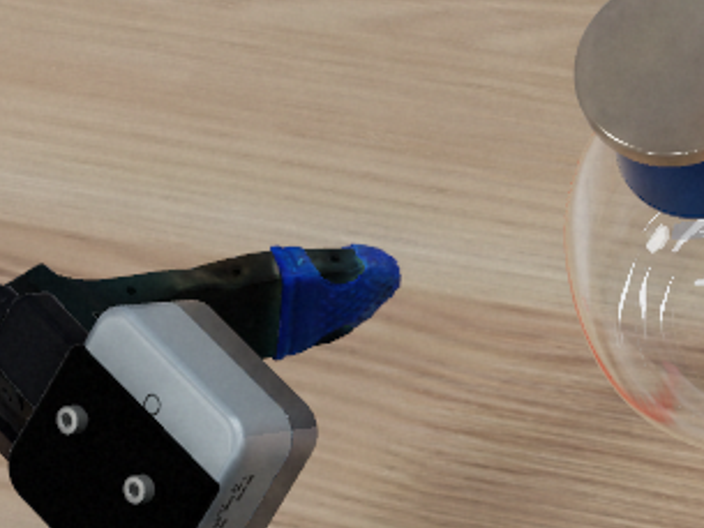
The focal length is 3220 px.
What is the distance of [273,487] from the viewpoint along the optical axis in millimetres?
594

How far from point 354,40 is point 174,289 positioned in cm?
26.4

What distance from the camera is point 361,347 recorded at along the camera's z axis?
2.961 feet

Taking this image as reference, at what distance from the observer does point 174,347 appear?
0.59 m

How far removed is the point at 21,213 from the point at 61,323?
0.35m

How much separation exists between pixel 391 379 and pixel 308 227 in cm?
5.5

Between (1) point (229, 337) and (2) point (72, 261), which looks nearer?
(1) point (229, 337)

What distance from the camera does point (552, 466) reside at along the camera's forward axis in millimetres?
873

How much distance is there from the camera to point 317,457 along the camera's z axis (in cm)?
89.3

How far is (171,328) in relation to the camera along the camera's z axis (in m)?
0.59

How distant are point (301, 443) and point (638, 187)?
0.20 meters

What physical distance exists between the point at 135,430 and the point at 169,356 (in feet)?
0.05

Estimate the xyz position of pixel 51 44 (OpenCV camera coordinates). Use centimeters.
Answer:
(-8.9, -6.5, 96.8)

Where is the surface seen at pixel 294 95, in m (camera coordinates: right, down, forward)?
(-0.017, -0.049, 0.939)

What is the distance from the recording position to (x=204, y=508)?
581mm

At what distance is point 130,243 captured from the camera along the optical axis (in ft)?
3.07

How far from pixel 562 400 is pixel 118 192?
152mm

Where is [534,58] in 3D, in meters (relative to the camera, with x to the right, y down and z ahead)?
(0.052, -0.059, 0.923)

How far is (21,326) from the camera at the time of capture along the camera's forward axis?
0.61 metres
